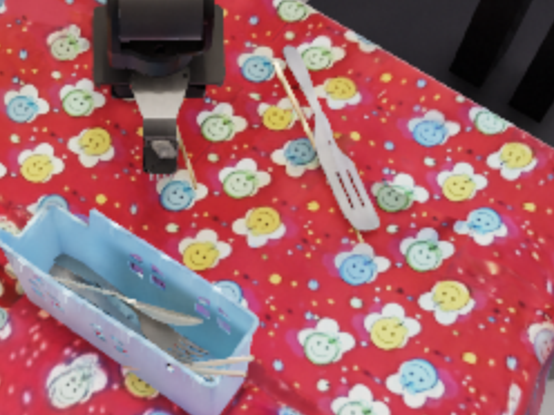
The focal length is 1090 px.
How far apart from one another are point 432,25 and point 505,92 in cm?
14.6

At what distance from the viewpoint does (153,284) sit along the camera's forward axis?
2.820 ft

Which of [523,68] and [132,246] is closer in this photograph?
[132,246]

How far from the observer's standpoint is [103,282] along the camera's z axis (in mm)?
885

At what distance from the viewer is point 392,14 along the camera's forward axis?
5.419ft

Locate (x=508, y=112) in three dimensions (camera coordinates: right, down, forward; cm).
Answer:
(32.2, -13.6, 159.7)

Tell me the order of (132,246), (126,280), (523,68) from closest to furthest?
(132,246) < (126,280) < (523,68)

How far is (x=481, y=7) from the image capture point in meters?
1.470

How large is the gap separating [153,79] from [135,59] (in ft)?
0.139

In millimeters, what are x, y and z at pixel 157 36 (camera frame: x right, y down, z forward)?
(-82, -118, 747)

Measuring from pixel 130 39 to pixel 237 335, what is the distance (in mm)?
242

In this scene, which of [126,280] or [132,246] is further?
[126,280]

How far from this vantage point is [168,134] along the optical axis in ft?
2.680

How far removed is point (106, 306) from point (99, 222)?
111mm

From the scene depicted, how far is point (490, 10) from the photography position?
146.4 centimetres

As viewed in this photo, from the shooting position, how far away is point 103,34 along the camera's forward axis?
82.8 cm

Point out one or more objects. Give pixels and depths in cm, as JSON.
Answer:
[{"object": "grey utensil", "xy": [363, 219], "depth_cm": 93.9}, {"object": "light blue utensil holder", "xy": [79, 230], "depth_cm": 86.0}]

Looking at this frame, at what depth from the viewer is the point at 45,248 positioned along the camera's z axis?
891mm
